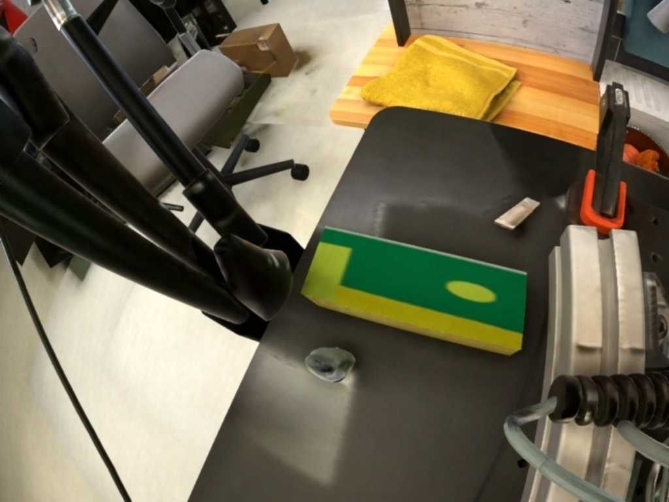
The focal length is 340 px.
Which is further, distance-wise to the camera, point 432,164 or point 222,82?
point 222,82

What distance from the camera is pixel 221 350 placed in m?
1.04

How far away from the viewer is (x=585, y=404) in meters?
0.08

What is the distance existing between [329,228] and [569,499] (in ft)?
0.59

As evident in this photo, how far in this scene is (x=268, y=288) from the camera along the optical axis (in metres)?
0.15

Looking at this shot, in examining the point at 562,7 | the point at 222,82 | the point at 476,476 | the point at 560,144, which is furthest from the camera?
the point at 222,82

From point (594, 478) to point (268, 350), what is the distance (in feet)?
0.62

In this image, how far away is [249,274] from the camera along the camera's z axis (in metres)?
0.14

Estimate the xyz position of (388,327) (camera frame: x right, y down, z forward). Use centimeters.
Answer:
(3.0, 4.3, 18.4)

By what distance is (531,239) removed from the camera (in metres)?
0.18

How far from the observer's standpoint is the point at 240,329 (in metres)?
0.19

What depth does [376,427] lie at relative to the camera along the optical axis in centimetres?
16.3

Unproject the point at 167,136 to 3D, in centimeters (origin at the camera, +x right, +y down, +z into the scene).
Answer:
(-7.9, -5.5, 14.1)

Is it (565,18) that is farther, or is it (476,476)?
(565,18)

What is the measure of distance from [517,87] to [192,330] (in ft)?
3.82

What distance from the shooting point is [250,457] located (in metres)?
0.17

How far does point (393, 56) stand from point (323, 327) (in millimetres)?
504

